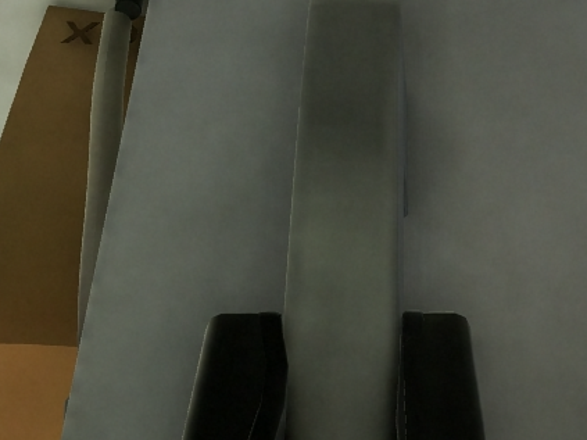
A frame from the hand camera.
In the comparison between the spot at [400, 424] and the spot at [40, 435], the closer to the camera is the spot at [400, 424].
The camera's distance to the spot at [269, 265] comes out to 6.7 in.
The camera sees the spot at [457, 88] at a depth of 7.5 in.
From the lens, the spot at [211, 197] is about 7.0 in away.
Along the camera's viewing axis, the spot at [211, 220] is 6.9 in out.
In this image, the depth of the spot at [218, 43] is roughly 7.9 in.
